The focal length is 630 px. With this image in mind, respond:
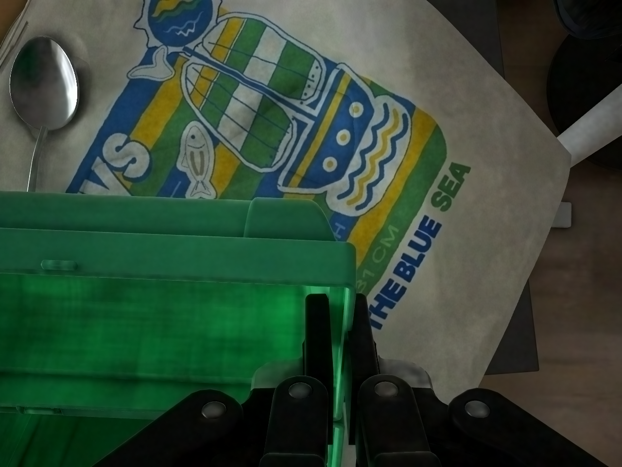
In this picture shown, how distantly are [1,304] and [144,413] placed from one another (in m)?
0.062

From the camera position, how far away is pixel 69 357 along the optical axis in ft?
0.683

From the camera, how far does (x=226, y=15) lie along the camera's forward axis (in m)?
0.324

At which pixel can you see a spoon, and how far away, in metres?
(41,105), 0.326 metres

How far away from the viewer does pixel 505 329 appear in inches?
12.01

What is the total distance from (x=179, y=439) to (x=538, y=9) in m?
1.340

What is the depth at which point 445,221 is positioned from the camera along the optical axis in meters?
0.307

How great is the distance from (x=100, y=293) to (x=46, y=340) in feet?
0.077

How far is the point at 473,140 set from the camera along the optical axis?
31.3 cm

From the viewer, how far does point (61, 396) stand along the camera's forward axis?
0.204 metres

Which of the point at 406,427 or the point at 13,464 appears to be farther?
the point at 13,464

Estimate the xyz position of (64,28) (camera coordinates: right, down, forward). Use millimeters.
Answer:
(-127, -105, 325)

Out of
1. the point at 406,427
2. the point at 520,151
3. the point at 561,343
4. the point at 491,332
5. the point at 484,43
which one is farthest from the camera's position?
the point at 561,343

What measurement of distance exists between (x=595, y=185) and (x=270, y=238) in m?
1.223

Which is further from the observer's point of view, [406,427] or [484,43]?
[484,43]

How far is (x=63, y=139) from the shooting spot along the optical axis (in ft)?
1.065

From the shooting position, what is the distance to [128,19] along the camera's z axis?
12.74 inches

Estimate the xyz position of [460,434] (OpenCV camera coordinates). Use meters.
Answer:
(0.030, 0.041, 0.128)
